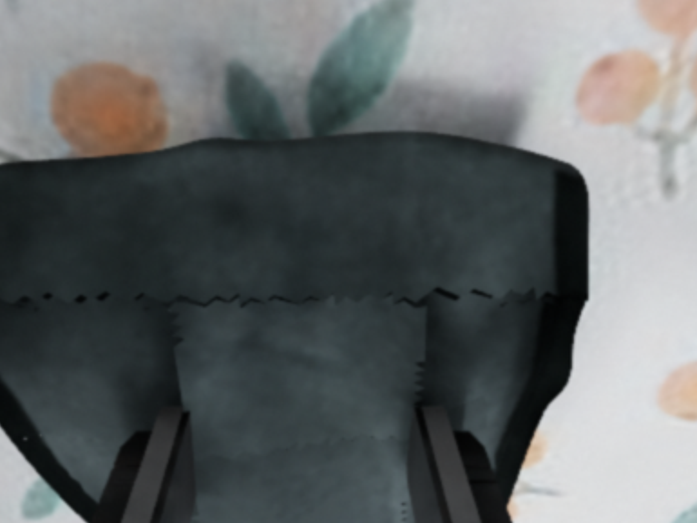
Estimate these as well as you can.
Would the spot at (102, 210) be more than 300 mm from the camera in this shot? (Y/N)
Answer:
N
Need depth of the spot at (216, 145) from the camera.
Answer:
134 mm
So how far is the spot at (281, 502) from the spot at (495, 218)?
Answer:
80 mm
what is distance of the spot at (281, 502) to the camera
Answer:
144 mm
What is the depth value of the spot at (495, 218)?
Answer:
130 mm
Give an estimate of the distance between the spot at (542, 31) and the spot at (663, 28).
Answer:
28 mm
